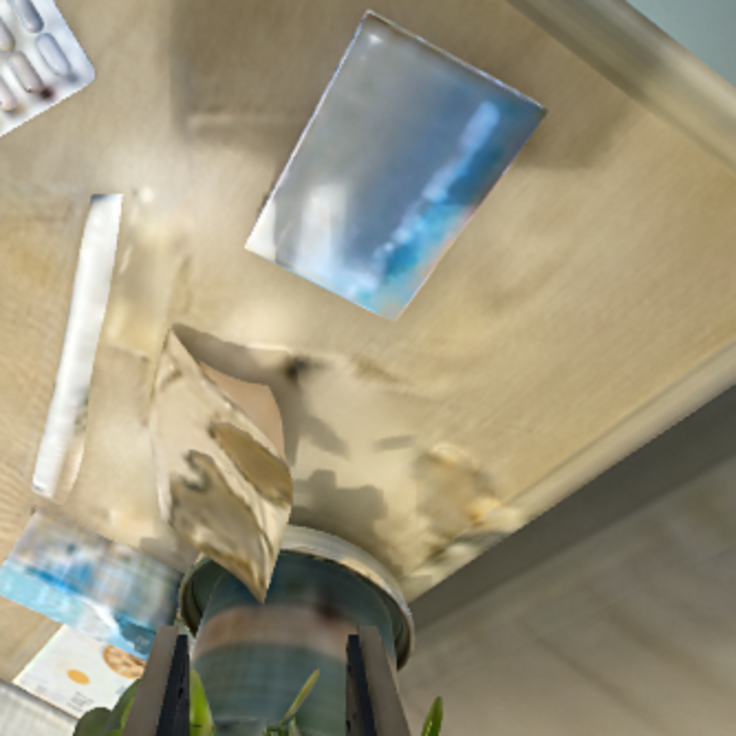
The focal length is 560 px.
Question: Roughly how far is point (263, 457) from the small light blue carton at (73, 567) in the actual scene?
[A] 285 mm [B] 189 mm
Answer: B

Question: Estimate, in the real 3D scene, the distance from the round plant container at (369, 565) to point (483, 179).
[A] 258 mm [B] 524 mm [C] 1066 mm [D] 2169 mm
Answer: A

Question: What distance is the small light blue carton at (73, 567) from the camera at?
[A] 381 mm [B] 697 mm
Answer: A

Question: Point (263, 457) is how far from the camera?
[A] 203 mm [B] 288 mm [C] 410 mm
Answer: B

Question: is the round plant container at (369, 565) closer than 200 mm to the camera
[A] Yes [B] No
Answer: B

